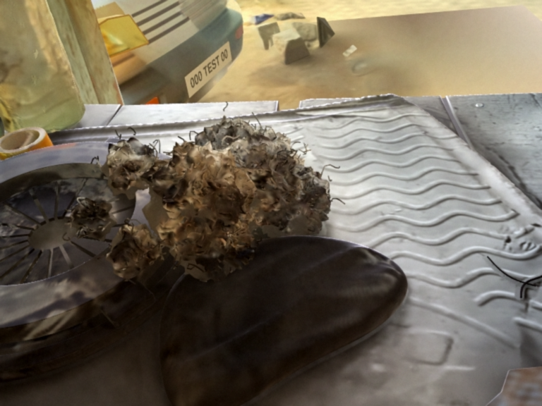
Q: Which object lies further away from the lens, the surface at 41,7 or the surface at 421,213? Tell me briefly.
A: The surface at 41,7 is farther.
Q: Work out how far the surface at 421,213 is from the surface at 312,109. (in cm) Tell me briefly.
A: roughly 19.0 cm
Q: How far is the surface at 103,158 from me, looking through this camera (cm)? Tell me briefly.
A: Approximately 39.0 cm.
Q: Which sits in front relative to the camera, the surface at 37,290 or the surface at 312,109? Tell me briefly.
A: It's the surface at 37,290.
